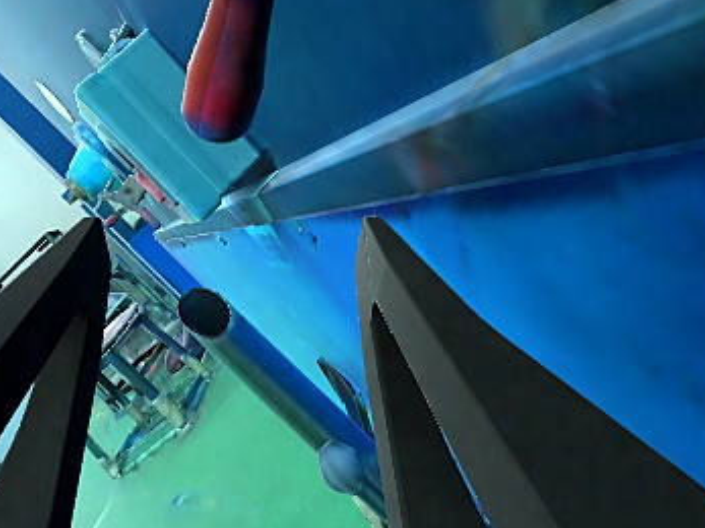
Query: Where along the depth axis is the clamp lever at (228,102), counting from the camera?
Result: 100mm
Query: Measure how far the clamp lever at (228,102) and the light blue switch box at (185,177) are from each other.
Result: 182mm
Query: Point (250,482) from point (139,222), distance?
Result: 865mm
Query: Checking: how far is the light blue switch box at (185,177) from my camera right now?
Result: 270mm
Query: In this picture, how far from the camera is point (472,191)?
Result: 146mm
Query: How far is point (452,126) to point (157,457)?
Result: 1714mm
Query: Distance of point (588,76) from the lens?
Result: 98mm
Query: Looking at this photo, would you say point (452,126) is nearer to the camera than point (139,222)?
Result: Yep
